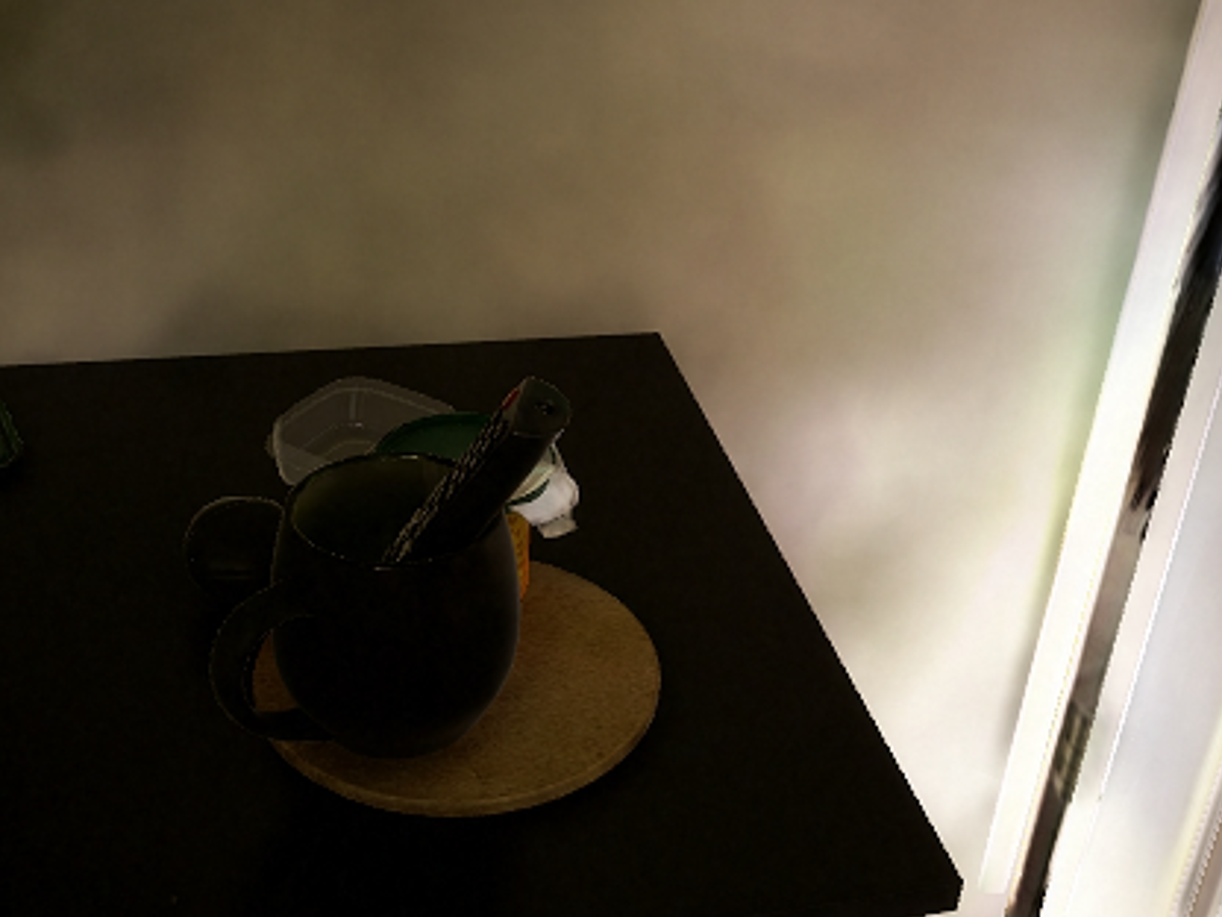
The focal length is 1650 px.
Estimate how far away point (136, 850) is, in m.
0.662
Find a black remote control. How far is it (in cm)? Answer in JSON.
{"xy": [459, 489], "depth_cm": 65.3}
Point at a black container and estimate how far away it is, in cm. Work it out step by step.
Position in the image: (421, 683)
Edges: (346, 748), (400, 453)
Apparent size = sqrt((400 - 346)**2 + (748 - 453)**2) = 300 px
Actual size ~ 12.7 cm
Depth = focal length * actual size / apparent size = 1650 * 12.7 / 300 = 69.8 cm
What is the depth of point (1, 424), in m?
0.916
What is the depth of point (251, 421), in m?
0.947
